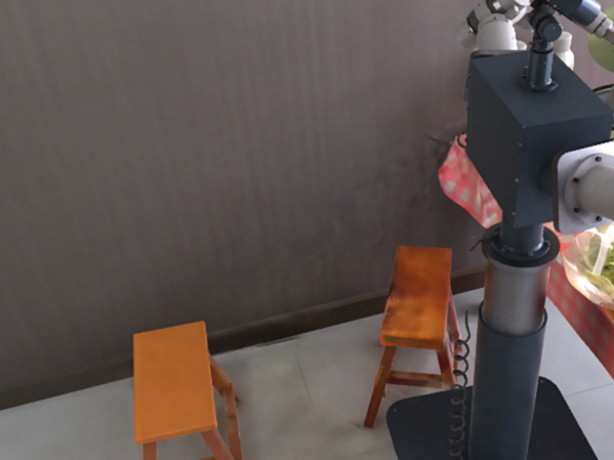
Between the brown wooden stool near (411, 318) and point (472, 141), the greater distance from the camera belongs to the brown wooden stool near (411, 318).
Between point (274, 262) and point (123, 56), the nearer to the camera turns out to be point (123, 56).
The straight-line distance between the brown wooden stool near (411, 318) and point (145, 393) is 0.82m.
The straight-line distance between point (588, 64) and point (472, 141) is 1.17m.
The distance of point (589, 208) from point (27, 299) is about 1.87m.
